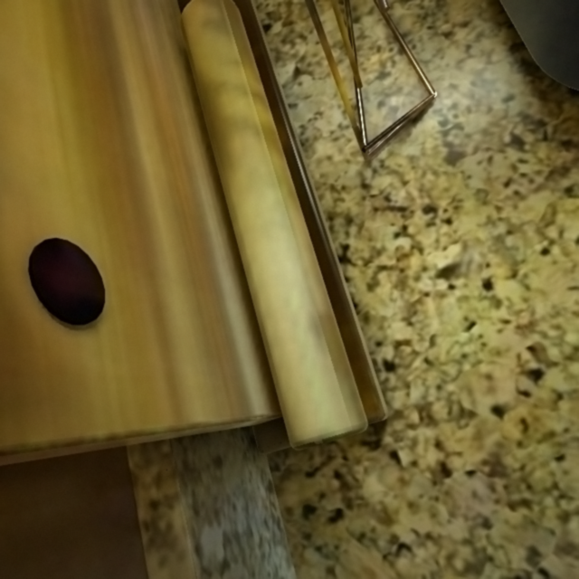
The distance between the lens and the spot at pixel x=154, y=406 is seventeen centimetres.
The wire rack at x=405, y=118 lies at roughly twenty-nine centimetres from the camera.
The spot at pixel x=471, y=543 sits twenty-five centimetres from the camera.
In camera coordinates, the spot at pixel x=546, y=85 has a depth of twenty-eight centimetres.
Of the spot at pixel x=128, y=183 and the spot at pixel x=227, y=80, the one in front from the camera's view is the spot at pixel x=128, y=183.
Relative to the camera, the spot at pixel x=108, y=488 sits at a depth of nineteen centimetres.
The depth of the spot at pixel x=32, y=535 is fifteen centimetres.
